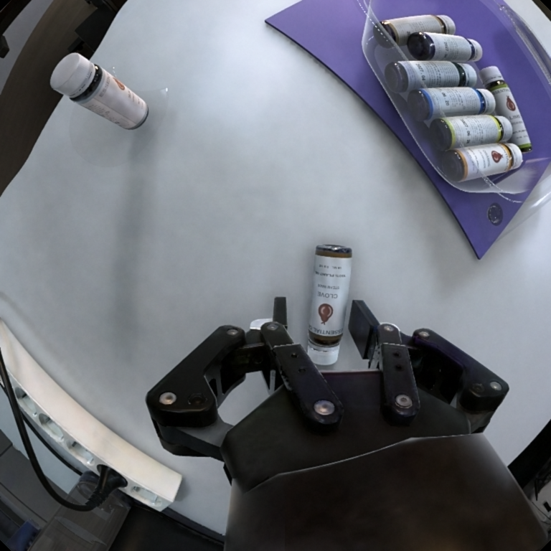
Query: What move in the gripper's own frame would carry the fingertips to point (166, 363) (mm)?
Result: 118 mm left, 54 mm down and 7 mm forward from the fingertips.
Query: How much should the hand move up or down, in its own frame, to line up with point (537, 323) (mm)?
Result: Just 30 mm down.
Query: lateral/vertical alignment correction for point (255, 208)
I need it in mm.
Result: Roughly 42 mm left and 64 mm up.
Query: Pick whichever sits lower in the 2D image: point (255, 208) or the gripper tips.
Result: In the 2D image, the gripper tips appear lower than point (255, 208).
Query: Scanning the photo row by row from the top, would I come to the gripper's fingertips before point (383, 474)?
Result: Yes.
